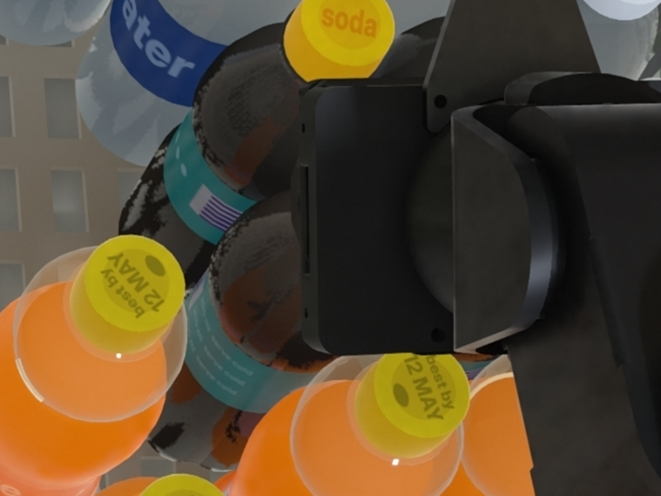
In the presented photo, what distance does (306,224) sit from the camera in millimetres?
782

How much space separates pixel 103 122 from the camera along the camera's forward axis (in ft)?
3.359

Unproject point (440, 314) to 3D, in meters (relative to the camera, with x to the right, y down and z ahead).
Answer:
(0.027, 0.016, 0.765)

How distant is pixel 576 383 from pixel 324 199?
112 mm

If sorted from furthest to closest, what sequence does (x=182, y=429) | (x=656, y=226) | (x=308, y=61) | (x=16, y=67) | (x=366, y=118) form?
(x=16, y=67) → (x=182, y=429) → (x=308, y=61) → (x=366, y=118) → (x=656, y=226)

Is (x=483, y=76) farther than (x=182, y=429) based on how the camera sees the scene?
No

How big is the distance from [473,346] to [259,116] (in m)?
0.215

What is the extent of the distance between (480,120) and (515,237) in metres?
0.048

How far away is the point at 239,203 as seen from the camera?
0.939 metres

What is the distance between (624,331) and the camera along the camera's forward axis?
0.646m

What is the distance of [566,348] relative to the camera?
66.9 centimetres

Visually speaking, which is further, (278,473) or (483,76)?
(278,473)

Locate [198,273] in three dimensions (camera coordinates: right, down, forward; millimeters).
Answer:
(-42, 8, 983)

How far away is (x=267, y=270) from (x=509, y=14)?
0.152 metres

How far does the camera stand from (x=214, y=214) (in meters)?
0.951

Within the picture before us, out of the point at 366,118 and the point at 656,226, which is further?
the point at 366,118

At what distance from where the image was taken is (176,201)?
964mm

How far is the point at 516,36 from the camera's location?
0.764 m

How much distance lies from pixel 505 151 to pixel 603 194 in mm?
29

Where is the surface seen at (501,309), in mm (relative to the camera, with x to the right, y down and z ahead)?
(37, 13, 681)

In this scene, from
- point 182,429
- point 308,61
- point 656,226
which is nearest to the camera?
point 656,226

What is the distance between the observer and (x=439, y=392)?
0.846 m

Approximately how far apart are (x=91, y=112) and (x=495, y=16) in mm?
291
